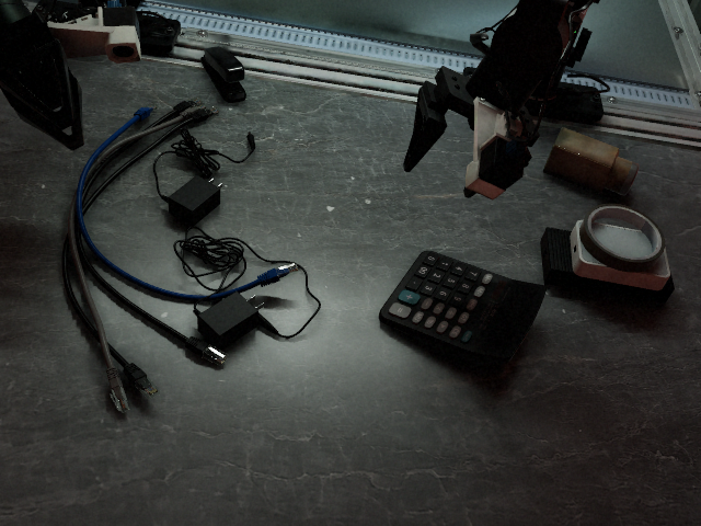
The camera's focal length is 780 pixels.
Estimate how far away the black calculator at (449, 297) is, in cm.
85.5
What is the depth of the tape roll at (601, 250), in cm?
81.6
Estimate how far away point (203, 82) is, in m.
1.056
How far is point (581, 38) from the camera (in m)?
1.002
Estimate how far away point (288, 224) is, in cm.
89.9
